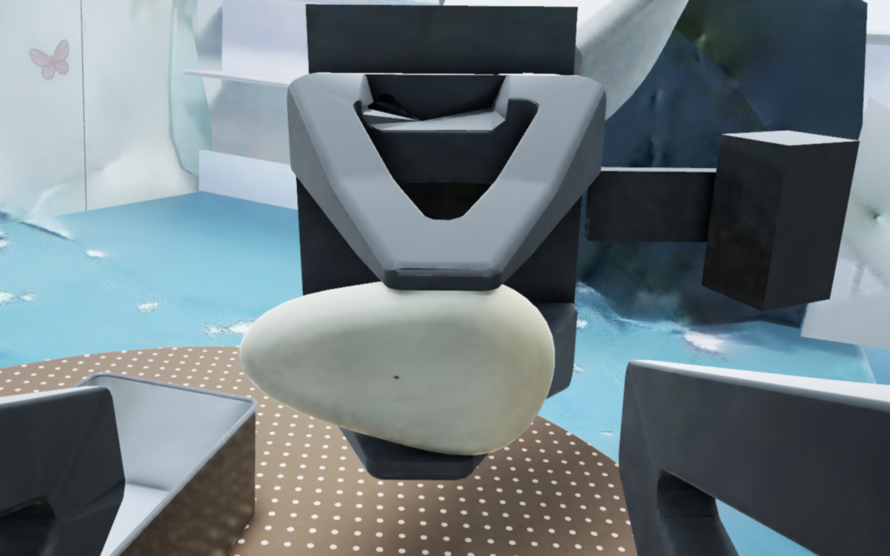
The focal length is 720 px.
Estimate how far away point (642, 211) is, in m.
0.202
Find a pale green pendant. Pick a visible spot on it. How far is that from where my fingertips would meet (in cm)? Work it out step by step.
Where the fingertips would meet: pixel (370, 426), depth ≈ 8.5 cm
Pale green pendant: pixel (336, 342), depth ≈ 9.5 cm
Ahead = object depth − fingertip depth = 9.5 − 8.5 = 1.0 cm
Right of the fingertips ≈ -0.5 cm
Down from the fingertips ≈ -0.9 cm
Straight-line distance = √(ahead² + right² + down²) = √(1.0² + (-0.5)² + (-0.9)²) = 1.4 cm
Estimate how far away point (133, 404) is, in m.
0.400
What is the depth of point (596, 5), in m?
0.276
